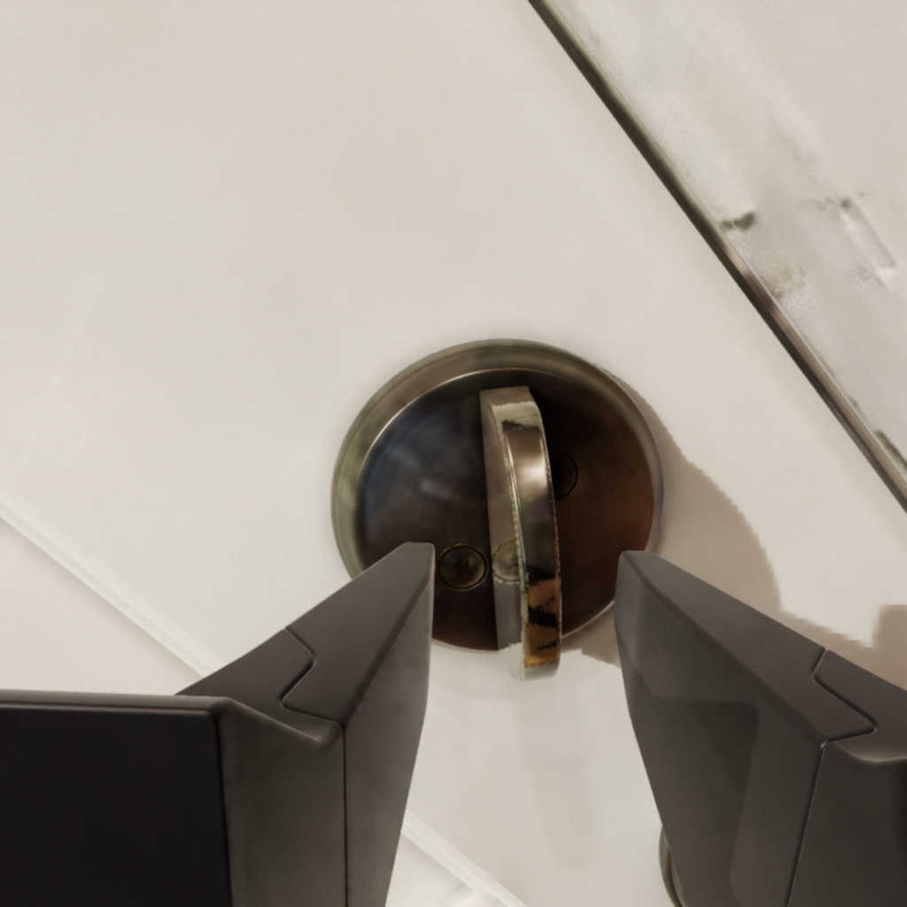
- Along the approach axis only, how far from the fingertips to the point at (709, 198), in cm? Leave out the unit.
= 5.0
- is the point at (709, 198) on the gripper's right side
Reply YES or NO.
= YES
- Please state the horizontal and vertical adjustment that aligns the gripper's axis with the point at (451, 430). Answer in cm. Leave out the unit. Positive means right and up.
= (-1.1, 1.1)
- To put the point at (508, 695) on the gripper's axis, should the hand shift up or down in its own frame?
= down
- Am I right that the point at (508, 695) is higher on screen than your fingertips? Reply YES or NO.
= NO
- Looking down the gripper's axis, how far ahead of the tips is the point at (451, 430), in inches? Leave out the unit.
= 1.4
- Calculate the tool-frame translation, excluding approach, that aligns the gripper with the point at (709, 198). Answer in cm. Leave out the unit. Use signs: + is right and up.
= (3.4, 4.9)
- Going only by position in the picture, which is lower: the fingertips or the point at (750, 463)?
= the fingertips
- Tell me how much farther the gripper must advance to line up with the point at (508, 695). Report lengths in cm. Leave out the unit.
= 4.5
